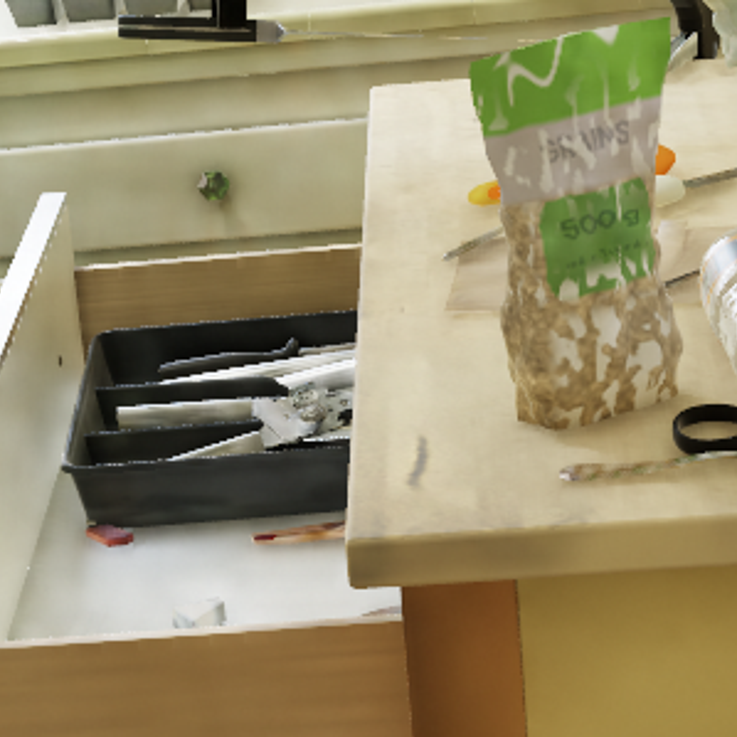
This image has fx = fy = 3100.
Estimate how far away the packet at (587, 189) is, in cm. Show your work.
Actual size ≈ 21.3 cm
Opposite edges: (567, 34), (616, 414)
Apparent size = sqrt((616 - 567)^2 + (414 - 34)^2) = 383 px
Distance = focal length * actual size / apparent size = 3100 * 21.3 / 383 = 172.4 cm
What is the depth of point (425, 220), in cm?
215.8
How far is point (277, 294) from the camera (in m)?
2.484
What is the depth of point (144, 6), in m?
3.019
